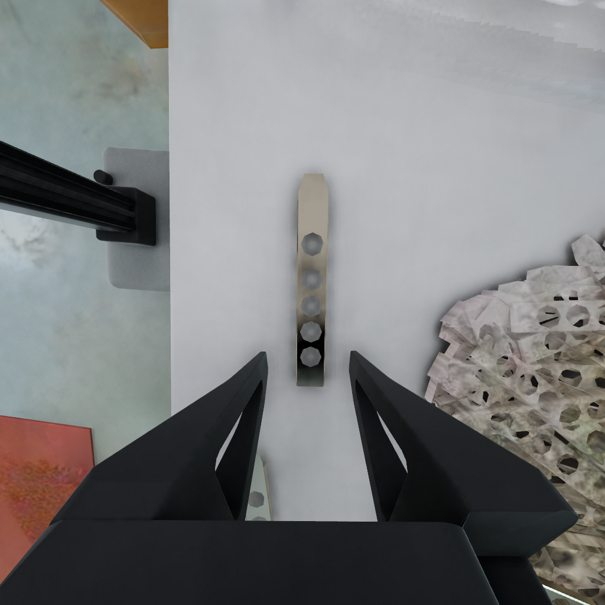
* **the metal bracket at (316, 217) depth (from camera):** 4.5 inches
* **the metal bracket at (316, 217) width (real):** 0.7 inches
* **longest side of the metal bracket at (316, 217):** 4.7 inches
